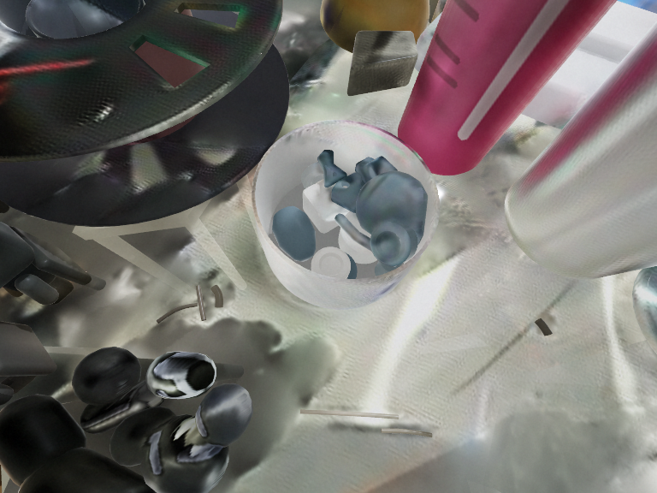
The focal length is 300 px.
[request] Could you check which is nearer to the camera, the spot at (145, 54) or the grey block seen at (390, 50)?
[reply] The spot at (145, 54) is closer to the camera.
[request] For this image, is the spot at (328, 237) less than 11 cm away from the camera?
[reply] No
[request] is the spot at (157, 154) more distant from the lens than the spot at (539, 60)
[reply] Yes
[request] Need depth of the spot at (44, 17) from the camera.
[reply] The spot at (44, 17) sits about 16 cm away.
[request] Which is the more distant of the spot at (14, 198) and the spot at (321, 123)?
[reply] The spot at (14, 198) is further away.
